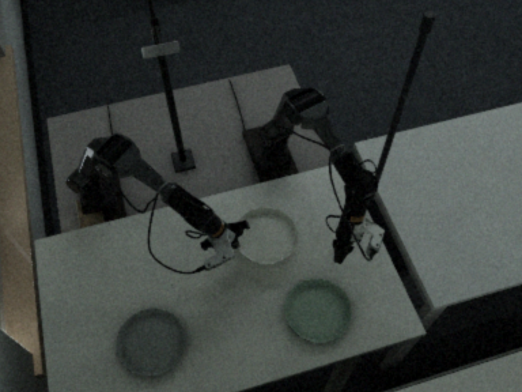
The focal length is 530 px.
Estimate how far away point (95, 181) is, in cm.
157.8
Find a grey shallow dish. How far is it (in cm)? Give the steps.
Pixel: (147, 355)
Opposite edges: (125, 367), (176, 316)
Size in pixels = √((176 - 125)² + (367 - 316)²) = 72 px
Physical size ≈ 18.4 cm
Depth = focal length · physical size / size in pixels = 530 · 18.4 / 72 = 135.4 cm
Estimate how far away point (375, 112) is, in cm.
280.2
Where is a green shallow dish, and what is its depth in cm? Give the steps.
Pixel: (321, 302)
Opposite edges: (284, 311), (351, 311)
Size in pixels = 351 - 284 = 67 px
Physical size ≈ 18.6 cm
Depth = focal length · physical size / size in pixels = 530 · 18.6 / 67 = 147.1 cm
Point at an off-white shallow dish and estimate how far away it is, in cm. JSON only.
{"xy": [265, 229], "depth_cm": 155.9}
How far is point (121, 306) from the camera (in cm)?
148.6
